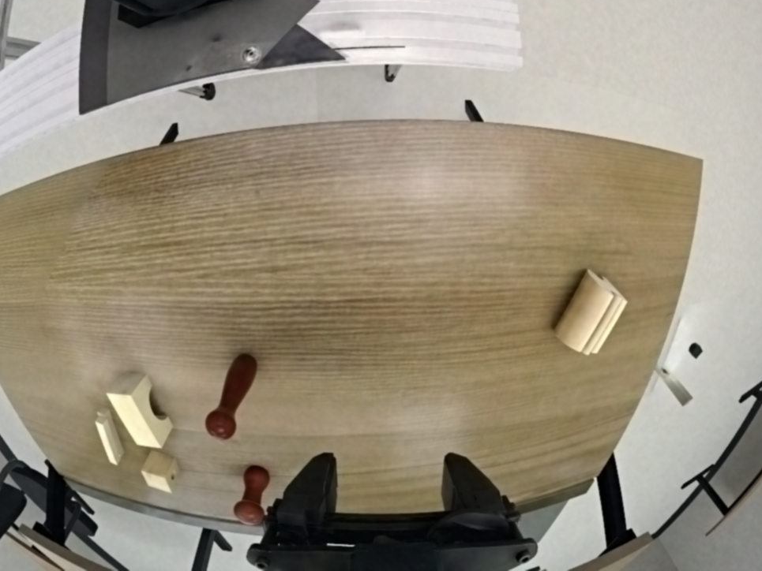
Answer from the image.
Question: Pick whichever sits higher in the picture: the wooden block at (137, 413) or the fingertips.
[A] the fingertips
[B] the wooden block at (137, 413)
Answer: B

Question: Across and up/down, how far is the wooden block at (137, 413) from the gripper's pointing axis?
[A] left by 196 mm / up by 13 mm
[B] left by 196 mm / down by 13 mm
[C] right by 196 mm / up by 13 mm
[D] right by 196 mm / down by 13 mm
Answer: B

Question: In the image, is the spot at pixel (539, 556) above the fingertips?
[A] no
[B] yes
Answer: A

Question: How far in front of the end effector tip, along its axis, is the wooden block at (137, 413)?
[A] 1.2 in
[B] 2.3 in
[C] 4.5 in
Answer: B

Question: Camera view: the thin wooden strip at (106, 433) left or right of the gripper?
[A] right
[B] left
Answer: B

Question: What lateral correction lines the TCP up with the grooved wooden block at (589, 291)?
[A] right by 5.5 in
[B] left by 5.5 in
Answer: A

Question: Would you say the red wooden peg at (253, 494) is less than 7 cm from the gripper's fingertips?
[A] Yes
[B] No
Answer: B

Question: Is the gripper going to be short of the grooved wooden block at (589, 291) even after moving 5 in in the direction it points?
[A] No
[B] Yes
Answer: A

